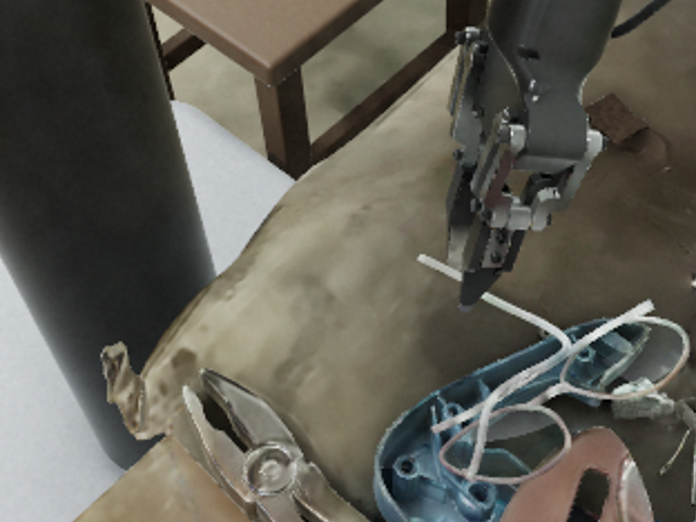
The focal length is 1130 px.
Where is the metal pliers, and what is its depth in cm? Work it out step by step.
Location: (297, 485)
Opposite edges: (245, 513), (304, 459)
Size in the image = √((304 - 245)² + (513 - 459)²) = 80 px
Actual size ≈ 3.9 cm
Distance = focal length · actual size / size in the image = 1130 · 3.9 / 80 = 55.1 cm
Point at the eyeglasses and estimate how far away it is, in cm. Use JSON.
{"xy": [527, 451], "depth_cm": 52.0}
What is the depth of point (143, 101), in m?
0.593
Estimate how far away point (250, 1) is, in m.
1.068
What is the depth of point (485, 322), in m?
0.603
